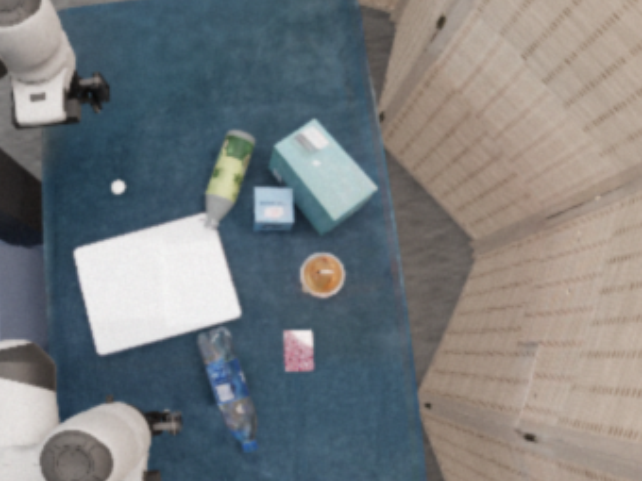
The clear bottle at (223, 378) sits 1044 mm from the camera.
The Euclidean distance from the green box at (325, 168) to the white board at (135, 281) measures 434 mm.
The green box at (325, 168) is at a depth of 1032 mm.
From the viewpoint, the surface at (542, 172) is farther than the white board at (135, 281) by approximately 268 mm.
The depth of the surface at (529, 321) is 1336 mm.
